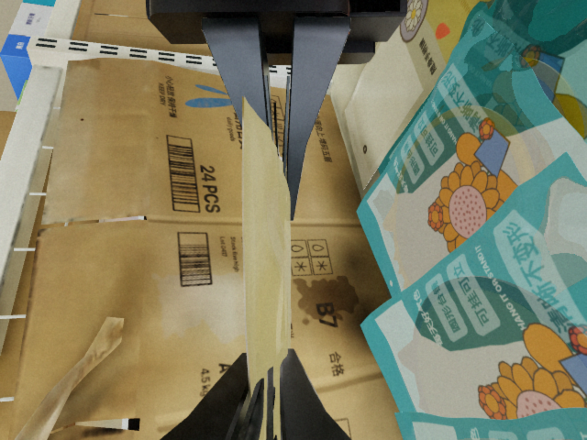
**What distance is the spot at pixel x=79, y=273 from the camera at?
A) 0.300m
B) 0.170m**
A) 0.300m

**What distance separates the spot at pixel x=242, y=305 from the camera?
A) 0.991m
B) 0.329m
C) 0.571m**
B) 0.329m

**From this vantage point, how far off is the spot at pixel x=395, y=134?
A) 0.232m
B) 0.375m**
B) 0.375m

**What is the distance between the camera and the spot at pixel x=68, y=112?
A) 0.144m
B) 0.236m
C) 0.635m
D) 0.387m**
D) 0.387m

